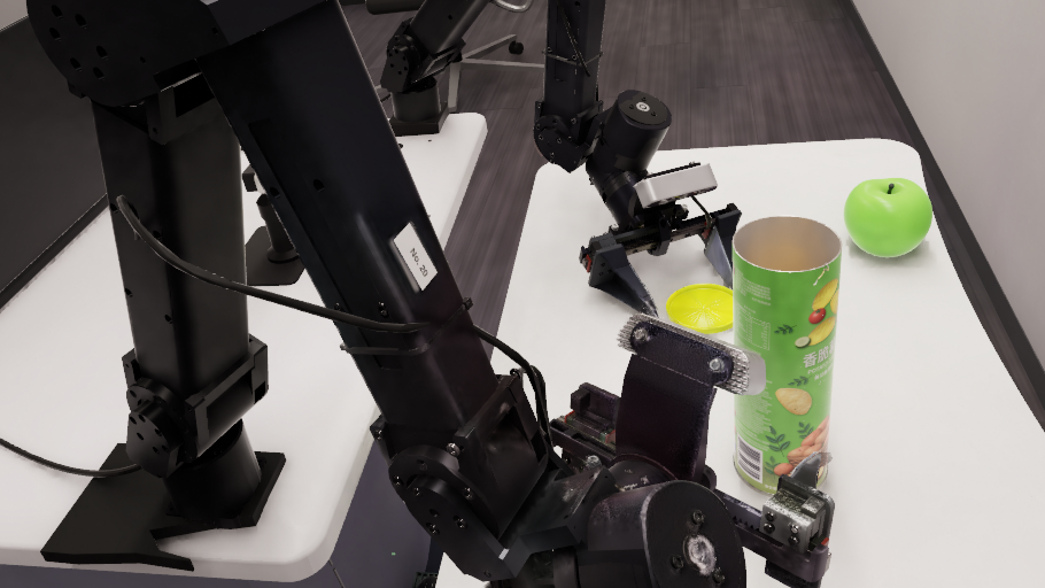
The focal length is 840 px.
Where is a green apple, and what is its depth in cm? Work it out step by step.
Pixel: (887, 232)
Endpoints: (887, 178), (887, 256)
Size in the image = 256 - 178 = 78 px
Real size ≈ 7.9 cm
Depth = focal length * real size / size in the image = 840 * 7.9 / 78 = 85.1 cm
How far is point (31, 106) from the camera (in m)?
0.857
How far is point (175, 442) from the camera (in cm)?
49.8
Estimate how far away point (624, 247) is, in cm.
84.3
